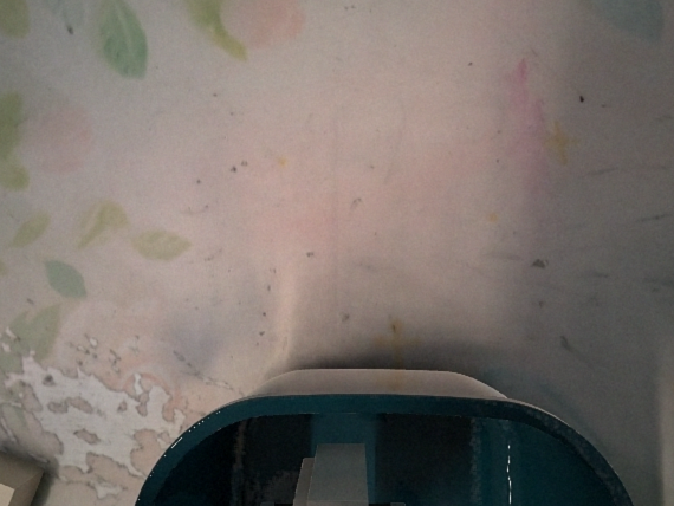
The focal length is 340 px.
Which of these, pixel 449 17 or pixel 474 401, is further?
pixel 449 17

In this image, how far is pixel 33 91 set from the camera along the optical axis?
19.2 cm

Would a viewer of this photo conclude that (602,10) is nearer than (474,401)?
No

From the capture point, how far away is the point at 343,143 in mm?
180

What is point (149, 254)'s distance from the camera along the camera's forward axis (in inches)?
7.40

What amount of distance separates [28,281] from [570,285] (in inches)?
11.17

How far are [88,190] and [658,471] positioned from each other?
0.326 metres

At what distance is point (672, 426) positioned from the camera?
0.558 feet

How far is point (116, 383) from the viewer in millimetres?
189

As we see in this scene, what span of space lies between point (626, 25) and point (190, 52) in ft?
0.777

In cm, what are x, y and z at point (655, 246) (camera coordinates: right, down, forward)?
(16.5, -0.4, 16.9)

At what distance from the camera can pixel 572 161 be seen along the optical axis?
0.564 feet

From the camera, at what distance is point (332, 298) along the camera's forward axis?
0.595ft

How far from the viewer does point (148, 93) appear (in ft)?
0.615

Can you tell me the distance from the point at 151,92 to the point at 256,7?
0.243ft

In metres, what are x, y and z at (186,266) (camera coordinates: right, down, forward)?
(-0.079, 0.006, 0.187)

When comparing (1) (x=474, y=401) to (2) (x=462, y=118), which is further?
(2) (x=462, y=118)

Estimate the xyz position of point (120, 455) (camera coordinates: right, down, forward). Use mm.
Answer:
(-110, 102, 189)

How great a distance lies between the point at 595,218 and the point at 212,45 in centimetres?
22.5

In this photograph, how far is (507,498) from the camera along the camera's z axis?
17.2 cm

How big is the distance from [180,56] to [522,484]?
0.918 feet
